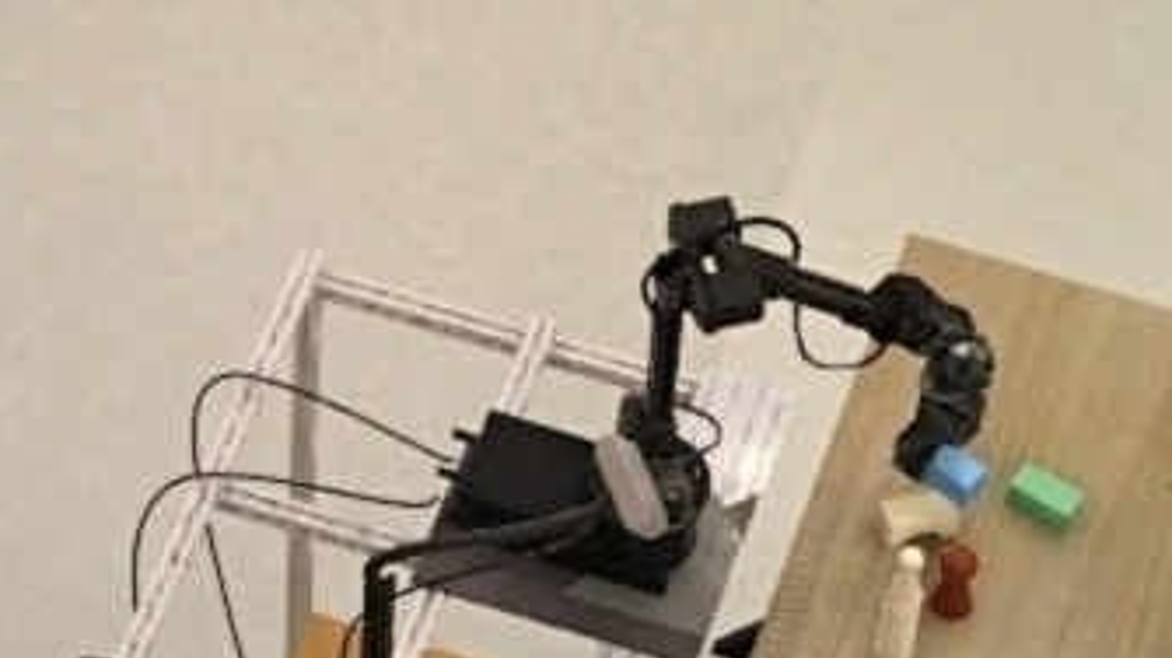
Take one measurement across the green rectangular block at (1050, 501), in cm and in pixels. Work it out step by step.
Physical size ≈ 6.3 cm
Edges: (1011, 479), (1078, 517)
Apparent size = √((1078 - 1011)² + (517 - 479)²) = 77 px
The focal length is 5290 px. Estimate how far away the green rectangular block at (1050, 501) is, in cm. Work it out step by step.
Distance = focal length × physical size / apparent size = 5290 × 6.3 / 77 = 432.8 cm
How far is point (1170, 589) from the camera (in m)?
4.338
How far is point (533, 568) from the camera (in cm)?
433.6
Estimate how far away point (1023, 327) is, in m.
4.502
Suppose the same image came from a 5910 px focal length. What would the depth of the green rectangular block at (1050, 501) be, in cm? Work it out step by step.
Distance = focal length × physical size / apparent size = 5910 × 6.3 / 77 = 483.5 cm
